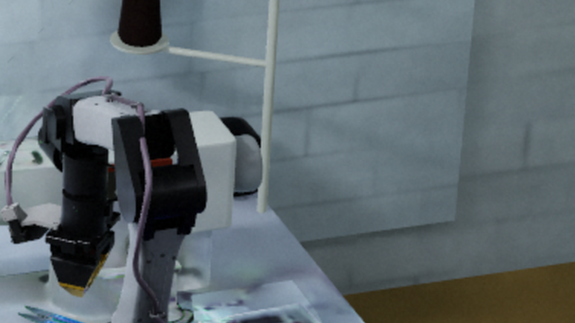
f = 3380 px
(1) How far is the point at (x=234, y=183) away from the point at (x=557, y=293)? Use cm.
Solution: approximately 65 centimetres
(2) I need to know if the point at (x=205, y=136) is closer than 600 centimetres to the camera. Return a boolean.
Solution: true
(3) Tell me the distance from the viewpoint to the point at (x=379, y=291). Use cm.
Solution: approximately 489 centimetres
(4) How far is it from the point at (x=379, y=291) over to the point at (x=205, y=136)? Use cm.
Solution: approximately 54 centimetres
